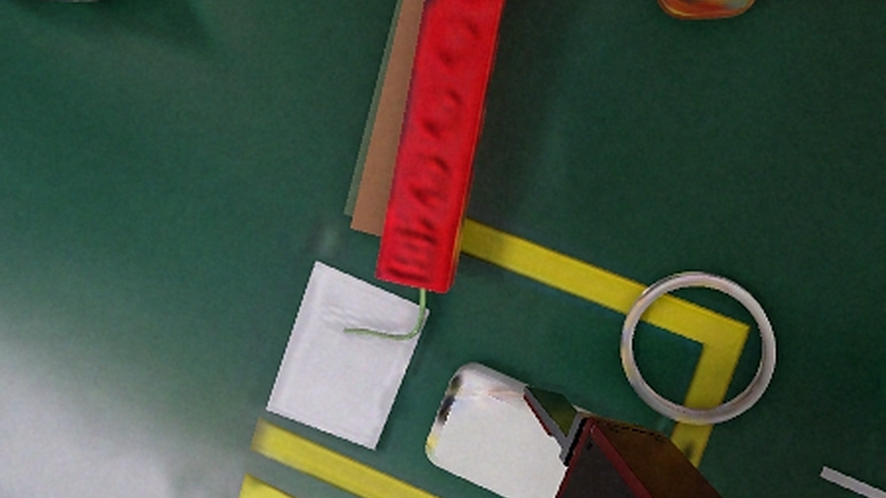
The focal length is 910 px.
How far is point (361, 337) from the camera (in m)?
0.584
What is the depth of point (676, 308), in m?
0.552
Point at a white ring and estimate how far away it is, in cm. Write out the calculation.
Pixel: (719, 284)
Edges: (642, 293), (752, 403)
Size in the image = sqrt((752 - 642)^2 + (403 - 293)^2) = 156 px
Actual size: about 9.1 cm
Depth = focal length * actual size / size in the image = 910 * 9.1 / 156 = 53.1 cm
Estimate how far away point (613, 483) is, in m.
0.382
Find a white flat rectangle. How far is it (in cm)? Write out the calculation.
Pixel: (312, 367)
Edges: (316, 426), (373, 285)
Size in the image = sqrt((373 - 316)^2 + (426 - 285)^2) = 152 px
Actual size: about 10.2 cm
Depth = focal length * actual size / size in the image = 910 * 10.2 / 152 = 61.1 cm
